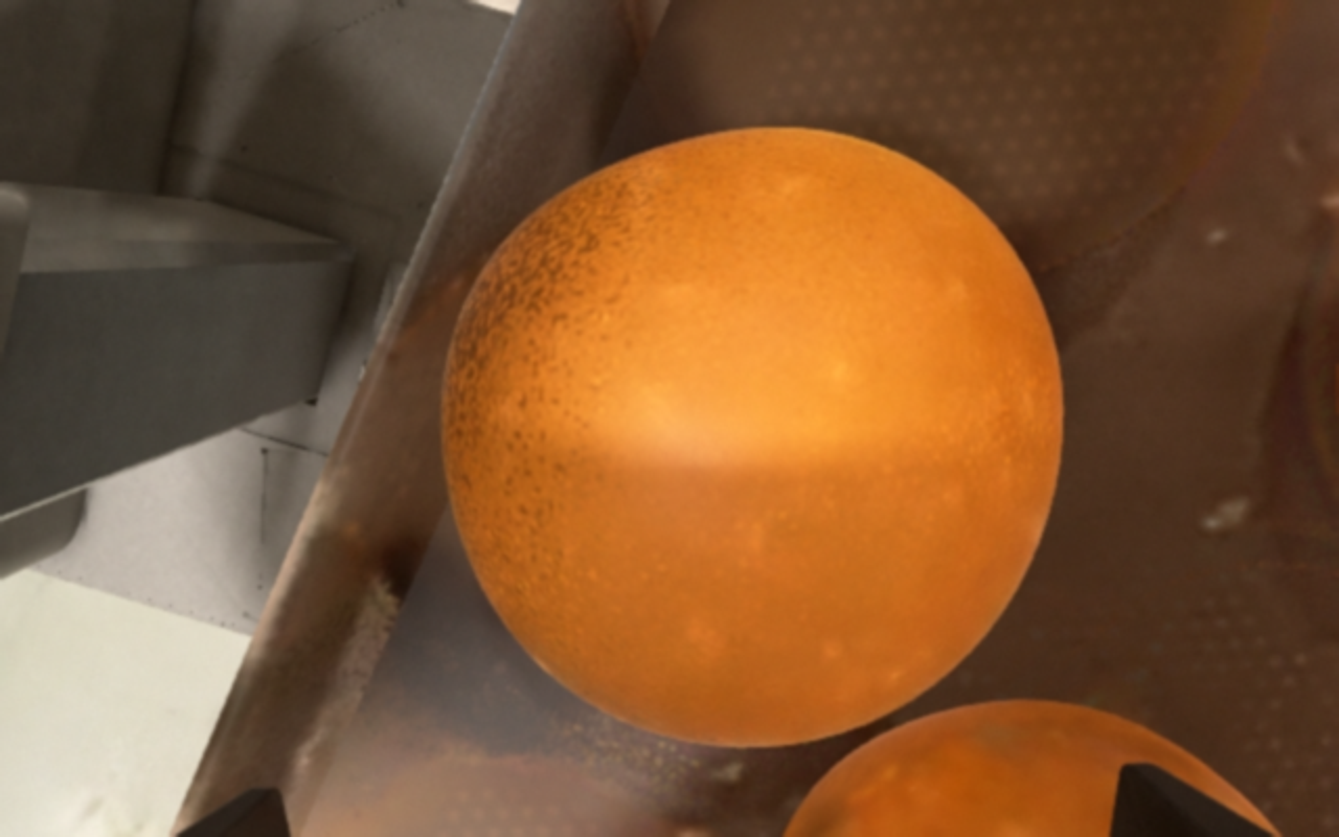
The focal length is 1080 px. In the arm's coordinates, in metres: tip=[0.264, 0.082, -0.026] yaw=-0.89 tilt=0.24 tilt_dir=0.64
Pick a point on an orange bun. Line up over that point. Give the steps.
Orange bun: pixel (689, 402)
Spot straight below the gripper: (692, 668)
Gap right in the picture ≈ 0.000 m
Gap up in the picture ≈ 0.038 m
Picture right, in the arm's axes = (cos(yaw), sin(yaw)) = (cos(-0.89), sin(-0.89)) = (0.629, -0.777)
Picture up, in the arm's axes = (-sin(yaw), cos(yaw)) = (0.777, 0.629)
Move = gap right × picture right + gap up × picture up = 0.000 × (0.629, -0.777) + 0.038 × (0.777, 0.629) = (0.030, 0.024) m
Goal = tip + move = (0.264, 0.082) + (0.030, 0.024) = (0.294, 0.106) m
Distance to move = √(0.030² + 0.024²) = 0.038 m
Lined up to begin with (within 0.02 m)? 0.038 ≥ 0.02, so no
